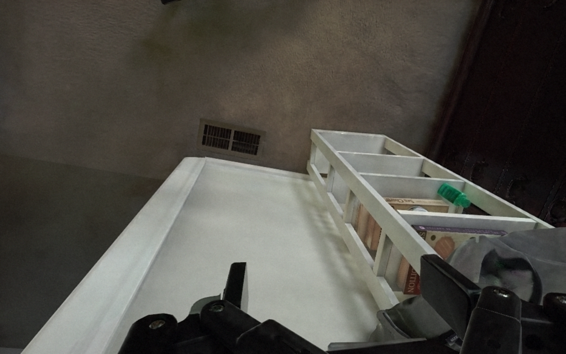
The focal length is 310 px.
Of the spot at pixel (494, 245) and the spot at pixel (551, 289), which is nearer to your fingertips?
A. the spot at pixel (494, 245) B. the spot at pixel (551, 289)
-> A. the spot at pixel (494, 245)
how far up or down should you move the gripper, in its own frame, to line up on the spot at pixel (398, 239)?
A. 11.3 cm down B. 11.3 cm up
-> A. 11.3 cm down
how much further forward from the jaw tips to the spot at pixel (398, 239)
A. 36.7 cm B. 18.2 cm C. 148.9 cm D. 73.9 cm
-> A. 36.7 cm
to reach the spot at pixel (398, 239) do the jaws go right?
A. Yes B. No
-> A. Yes
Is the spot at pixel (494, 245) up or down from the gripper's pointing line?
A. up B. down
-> B. down
